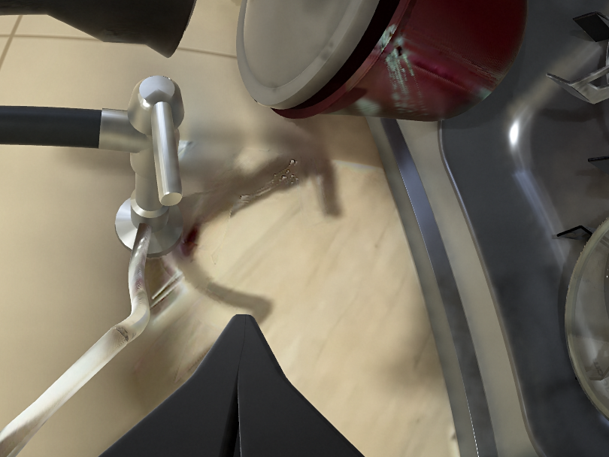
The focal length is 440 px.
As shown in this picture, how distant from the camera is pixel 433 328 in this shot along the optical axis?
1.274 ft

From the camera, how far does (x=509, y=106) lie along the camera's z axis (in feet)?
1.428

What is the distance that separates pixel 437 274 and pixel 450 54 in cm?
20.2

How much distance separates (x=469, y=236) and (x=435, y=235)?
0.136 feet

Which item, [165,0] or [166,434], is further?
[165,0]

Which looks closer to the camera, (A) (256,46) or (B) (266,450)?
(B) (266,450)

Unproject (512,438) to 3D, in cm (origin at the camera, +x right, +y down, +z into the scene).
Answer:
(17.8, 16.9, 30.6)

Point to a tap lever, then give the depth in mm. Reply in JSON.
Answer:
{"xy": [162, 131], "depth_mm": 182}

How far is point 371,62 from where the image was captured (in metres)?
0.259

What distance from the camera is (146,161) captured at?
219 millimetres

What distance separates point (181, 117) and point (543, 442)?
348 millimetres

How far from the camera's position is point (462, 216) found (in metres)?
0.390

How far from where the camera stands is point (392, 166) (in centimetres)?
46.3

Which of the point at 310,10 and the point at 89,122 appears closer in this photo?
the point at 89,122

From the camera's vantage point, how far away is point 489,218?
39.5cm

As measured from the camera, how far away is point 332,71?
11.60 inches

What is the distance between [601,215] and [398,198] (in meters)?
0.213

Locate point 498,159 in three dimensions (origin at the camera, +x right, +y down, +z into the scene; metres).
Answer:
(0.214, -0.078, 0.445)
